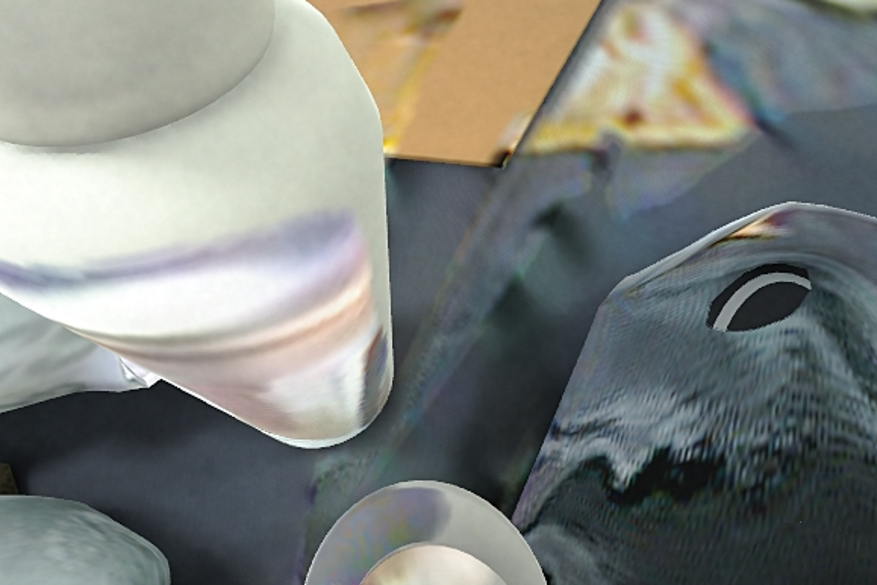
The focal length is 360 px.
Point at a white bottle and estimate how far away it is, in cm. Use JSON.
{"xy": [144, 255], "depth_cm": 5.6}
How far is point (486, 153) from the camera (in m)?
0.296
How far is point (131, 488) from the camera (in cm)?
20.1
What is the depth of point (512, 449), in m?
0.206
